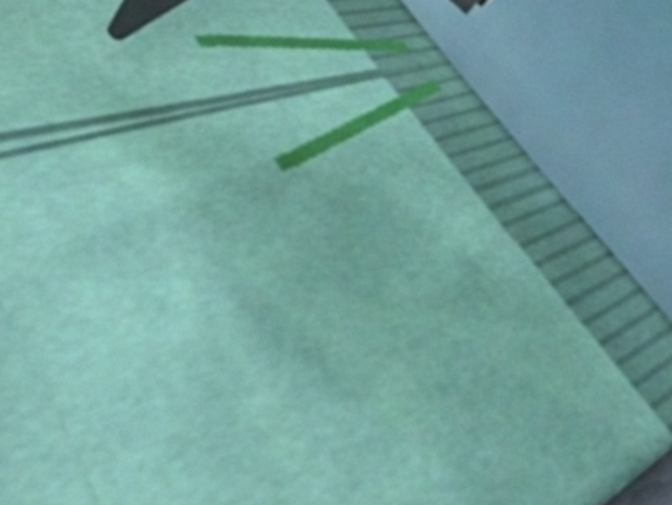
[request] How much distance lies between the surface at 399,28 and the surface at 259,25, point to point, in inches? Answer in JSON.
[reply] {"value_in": 2.1}
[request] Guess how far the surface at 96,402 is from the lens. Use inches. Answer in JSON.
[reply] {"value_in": 7.0}
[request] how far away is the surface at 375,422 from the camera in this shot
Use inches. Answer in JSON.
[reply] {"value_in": 7.8}
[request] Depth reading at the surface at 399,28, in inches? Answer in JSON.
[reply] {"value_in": 11.4}
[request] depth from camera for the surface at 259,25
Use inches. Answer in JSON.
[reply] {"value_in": 10.4}
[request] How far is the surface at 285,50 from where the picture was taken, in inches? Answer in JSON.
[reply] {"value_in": 10.3}
